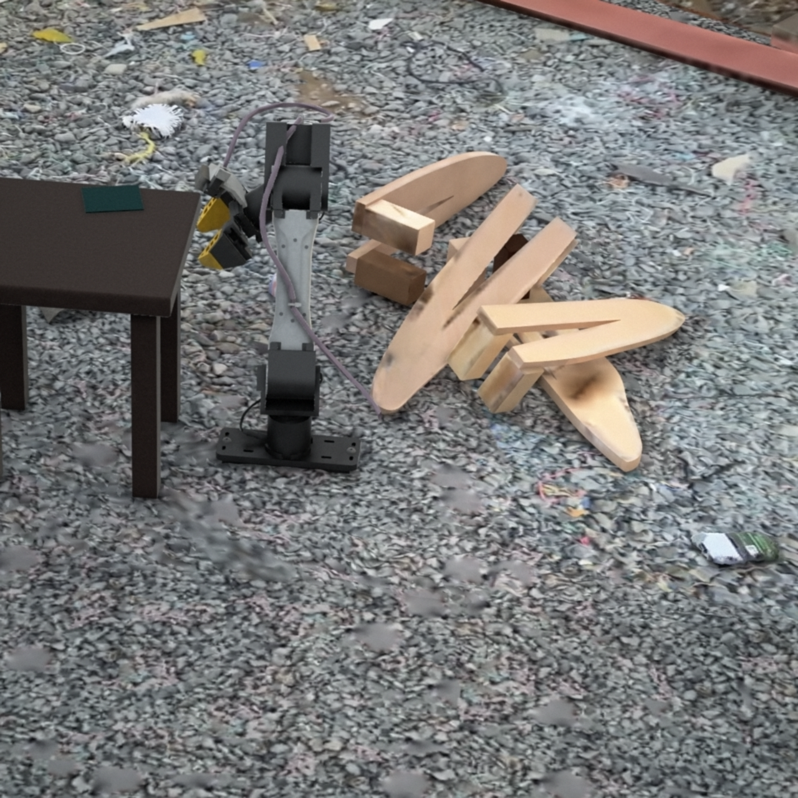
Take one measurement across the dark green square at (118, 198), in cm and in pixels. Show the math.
Physical size ≈ 8.0 cm
Edges: (83, 200), (141, 197)
Apparent size = √((141 − 83)² + (200 − 197)²) = 58 px
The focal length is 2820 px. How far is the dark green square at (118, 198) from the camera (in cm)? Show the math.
Depth = focal length × physical size / apparent size = 2820 × 8.0 / 58 = 389.0 cm
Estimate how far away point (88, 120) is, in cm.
479.8
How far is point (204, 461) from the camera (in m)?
3.963
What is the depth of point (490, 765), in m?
3.462
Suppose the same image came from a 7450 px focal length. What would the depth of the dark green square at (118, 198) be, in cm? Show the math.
Depth = focal length × physical size / apparent size = 7450 × 8.0 / 58 = 1027.6 cm
